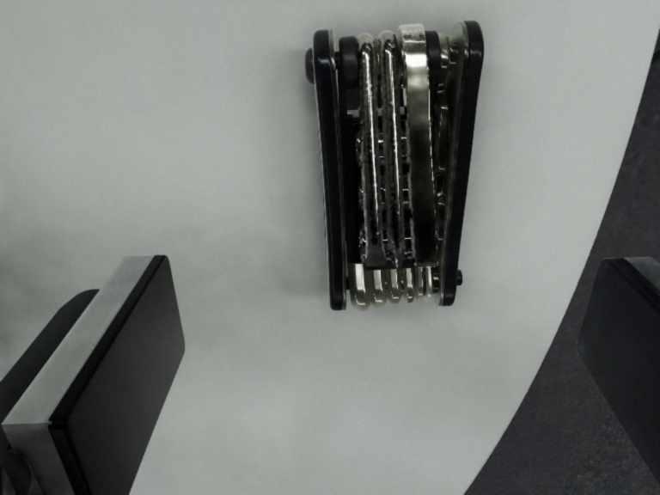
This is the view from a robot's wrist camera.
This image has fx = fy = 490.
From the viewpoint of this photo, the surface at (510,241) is 17.7 centimetres away.
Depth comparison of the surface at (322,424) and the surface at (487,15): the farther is the surface at (322,424).
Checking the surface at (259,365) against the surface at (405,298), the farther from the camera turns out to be the surface at (259,365).
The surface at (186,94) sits 15.4 centimetres from the camera.
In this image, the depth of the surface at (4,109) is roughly 15.6 centimetres.
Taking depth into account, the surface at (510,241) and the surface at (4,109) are 17.5 centimetres apart.
